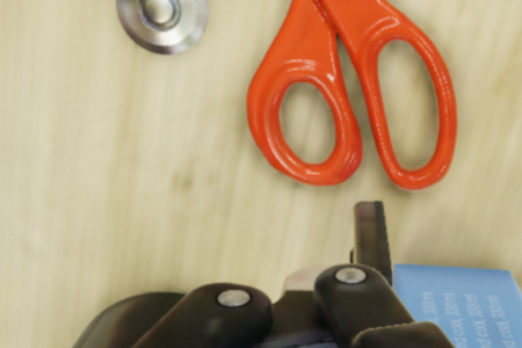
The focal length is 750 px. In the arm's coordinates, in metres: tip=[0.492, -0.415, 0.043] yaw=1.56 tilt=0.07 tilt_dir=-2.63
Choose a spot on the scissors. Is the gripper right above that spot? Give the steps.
Scissors: pixel (295, 46)
Going straight down, the gripper lands at: (429, 113)
Error right in the image ≈ -0.050 m
Error up in the image ≈ 0.023 m
Image right, in the arm's axes = (cos(yaw), sin(yaw)) = (cos(1.56), sin(1.56)) = (0.011, 1.000)
Image up, in the arm's axes = (-sin(yaw), cos(yaw)) = (-1.000, 0.011)
Move = error right · image right + error up · image up = -0.050 · (0.011, 1.000) + 0.023 · (-1.000, 0.011) = (-0.024, -0.050) m
Target = tip + move = (0.492, -0.415) + (-0.024, -0.050) = (0.468, -0.465) m
Distance to move = √((-0.024)² + (-0.050)²) = 0.055 m
Lined up (within 0.02 m)? 0.055 ≥ 0.02, so no
